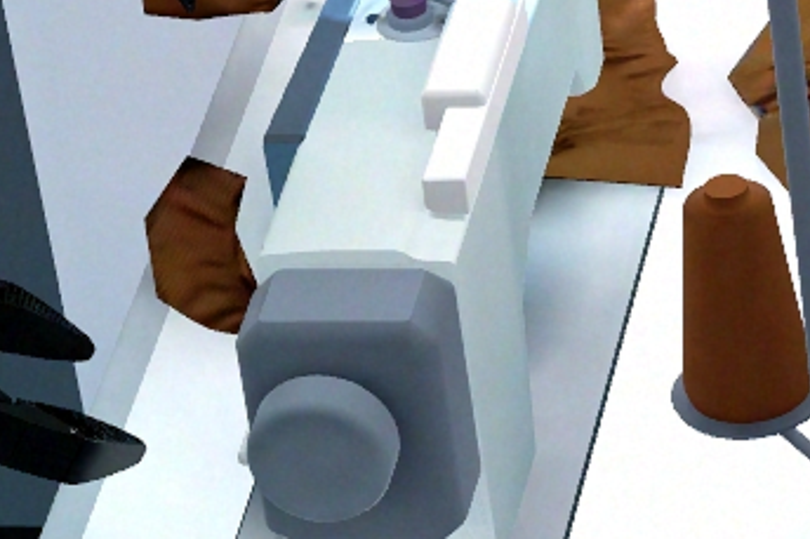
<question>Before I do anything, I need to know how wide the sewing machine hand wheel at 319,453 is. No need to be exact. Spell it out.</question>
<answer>Eight centimetres</answer>
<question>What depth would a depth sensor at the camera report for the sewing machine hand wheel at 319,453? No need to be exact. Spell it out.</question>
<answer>Three hundred twenty-six centimetres</answer>
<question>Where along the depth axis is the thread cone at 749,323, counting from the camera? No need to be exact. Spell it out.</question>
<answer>Three hundred thirteen centimetres</answer>
